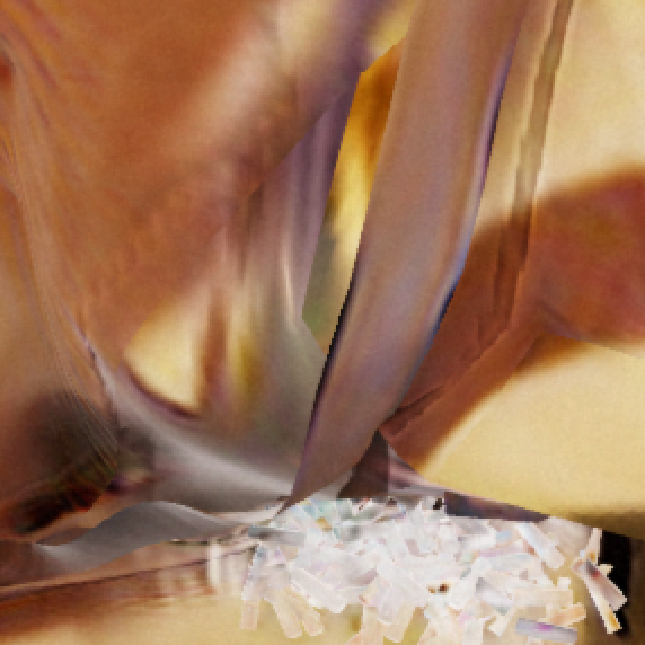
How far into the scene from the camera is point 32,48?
0.083m

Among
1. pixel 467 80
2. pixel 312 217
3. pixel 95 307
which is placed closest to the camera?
pixel 467 80

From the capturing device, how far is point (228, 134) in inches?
2.72

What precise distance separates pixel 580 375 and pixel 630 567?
112 mm

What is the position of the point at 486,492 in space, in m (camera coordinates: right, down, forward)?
(0.021, 0.022, 0.068)

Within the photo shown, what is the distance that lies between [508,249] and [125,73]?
2.29 inches

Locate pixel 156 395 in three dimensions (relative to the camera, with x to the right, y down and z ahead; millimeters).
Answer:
(-28, 12, 89)

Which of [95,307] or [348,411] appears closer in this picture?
[348,411]

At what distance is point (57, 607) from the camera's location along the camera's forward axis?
5.65 inches

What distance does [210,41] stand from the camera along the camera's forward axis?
64 mm

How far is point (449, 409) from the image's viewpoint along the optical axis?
6.6cm

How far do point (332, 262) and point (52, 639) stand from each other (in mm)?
148

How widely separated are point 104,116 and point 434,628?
0.474 feet

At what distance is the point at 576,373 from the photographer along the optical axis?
65 mm

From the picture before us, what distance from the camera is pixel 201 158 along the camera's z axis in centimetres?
7.2

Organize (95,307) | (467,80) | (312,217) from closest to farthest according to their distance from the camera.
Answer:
(467,80) → (312,217) → (95,307)

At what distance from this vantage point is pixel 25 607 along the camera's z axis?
140mm

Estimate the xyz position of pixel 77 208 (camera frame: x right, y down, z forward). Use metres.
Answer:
(-0.041, -0.019, 0.085)

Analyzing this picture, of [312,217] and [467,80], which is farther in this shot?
[312,217]

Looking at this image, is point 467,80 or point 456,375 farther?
point 456,375

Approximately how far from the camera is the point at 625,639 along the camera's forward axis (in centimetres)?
12.1

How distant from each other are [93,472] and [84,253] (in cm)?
8.7
